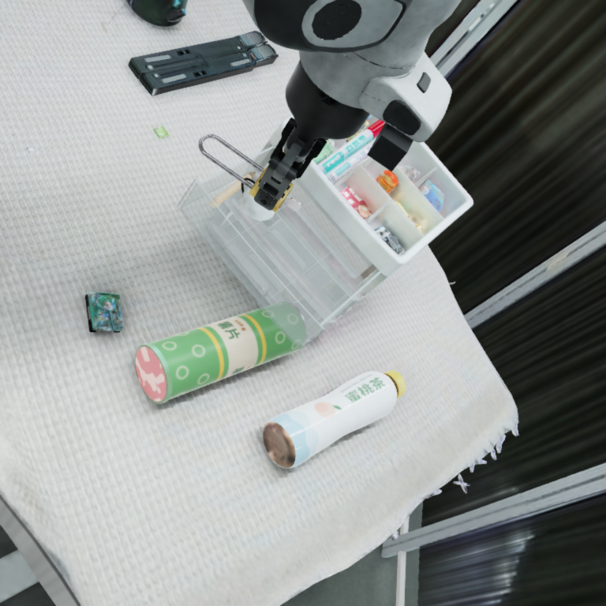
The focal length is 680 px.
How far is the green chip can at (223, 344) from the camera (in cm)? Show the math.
Physical span ≈ 6.5 cm
Endpoints: (216, 322), (234, 374)
Span in the image = √((234 − 216)² + (374 − 322)²) = 55 px
Distance = focal length × physical span / span in the image = 680 × 6.5 / 55 = 80.4 cm
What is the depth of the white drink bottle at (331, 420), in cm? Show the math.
Physical span ≈ 5.3 cm
Endpoints: (320, 397), (340, 437)
Span in the image = √((340 − 320)² + (437 − 397)²) = 45 px
Distance = focal length × physical span / span in the image = 680 × 5.3 / 45 = 80.1 cm
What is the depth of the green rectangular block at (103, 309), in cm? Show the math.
Physical span ≈ 4.7 cm
Endpoints: (101, 291), (106, 330)
Span in the image = √((106 − 101)² + (330 − 291)²) = 39 px
Distance = focal length × physical span / span in the image = 680 × 4.7 / 39 = 81.9 cm
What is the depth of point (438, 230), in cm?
79.9
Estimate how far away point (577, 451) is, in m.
1.292
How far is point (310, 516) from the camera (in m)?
0.798
